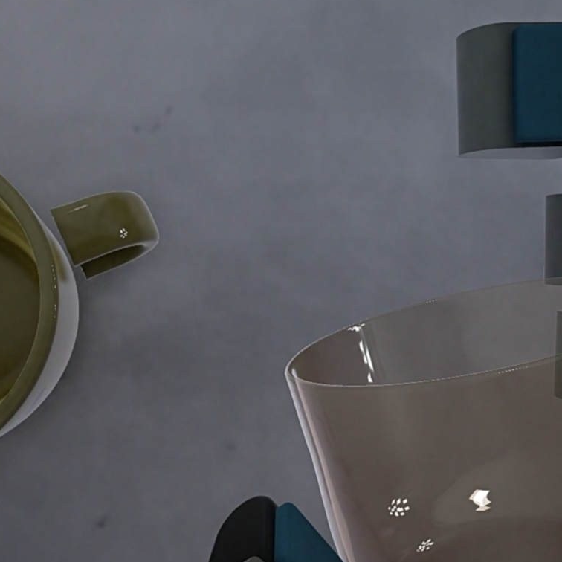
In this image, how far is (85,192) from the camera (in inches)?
8.19

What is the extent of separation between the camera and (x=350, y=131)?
23.8cm

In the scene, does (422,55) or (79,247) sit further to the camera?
(422,55)

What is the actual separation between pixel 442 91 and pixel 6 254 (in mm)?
199

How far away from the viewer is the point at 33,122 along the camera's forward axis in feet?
0.678

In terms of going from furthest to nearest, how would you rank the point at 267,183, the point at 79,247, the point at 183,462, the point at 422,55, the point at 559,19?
the point at 559,19, the point at 422,55, the point at 267,183, the point at 183,462, the point at 79,247

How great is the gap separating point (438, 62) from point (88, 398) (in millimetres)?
212

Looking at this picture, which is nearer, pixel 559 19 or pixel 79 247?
pixel 79 247

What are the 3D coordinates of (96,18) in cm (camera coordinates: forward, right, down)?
(21.7, -7.4, -10.6)

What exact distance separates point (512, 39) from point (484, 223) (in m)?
0.153

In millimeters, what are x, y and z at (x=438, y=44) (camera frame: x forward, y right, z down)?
(255, 74, -112)

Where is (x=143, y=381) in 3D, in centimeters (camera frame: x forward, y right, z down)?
(20.5, -5.2, 3.8)

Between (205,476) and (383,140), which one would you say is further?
(383,140)

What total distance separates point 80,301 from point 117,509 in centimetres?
7.7

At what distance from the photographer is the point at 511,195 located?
10.01 inches

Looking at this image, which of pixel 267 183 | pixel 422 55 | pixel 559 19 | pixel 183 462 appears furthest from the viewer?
pixel 559 19

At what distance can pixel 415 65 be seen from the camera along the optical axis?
0.250 m

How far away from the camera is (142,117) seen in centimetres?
21.7

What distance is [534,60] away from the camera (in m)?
0.104

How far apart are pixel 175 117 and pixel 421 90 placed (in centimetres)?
11.4

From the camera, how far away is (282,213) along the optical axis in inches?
8.90

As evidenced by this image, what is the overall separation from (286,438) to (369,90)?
156mm

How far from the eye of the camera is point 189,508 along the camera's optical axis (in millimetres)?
203
